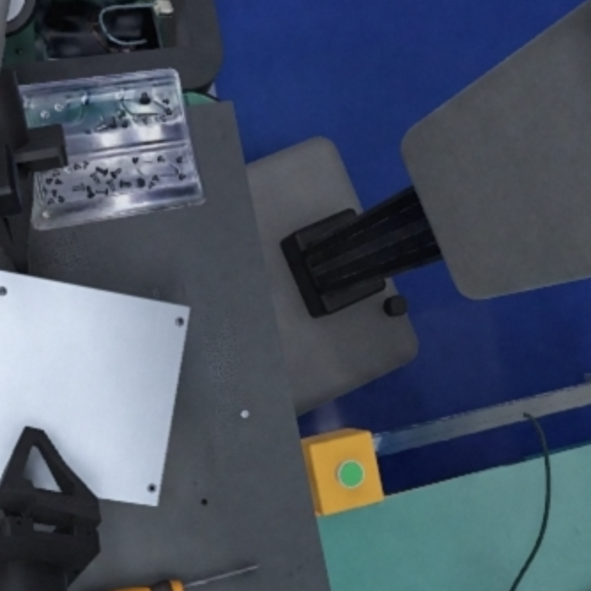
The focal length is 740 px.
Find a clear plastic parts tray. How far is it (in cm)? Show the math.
Location: (76, 101)
Edges: (102, 76), (118, 217)
Apparent span = sqrt((118 - 102)^2 + (217 - 76)^2) = 142 px
True span: about 11.6 cm
Depth = focal length * true span / apparent span = 740 * 11.6 / 142 = 60.5 cm
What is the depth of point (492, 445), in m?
1.656
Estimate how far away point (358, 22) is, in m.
1.613
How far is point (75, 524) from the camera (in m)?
0.467
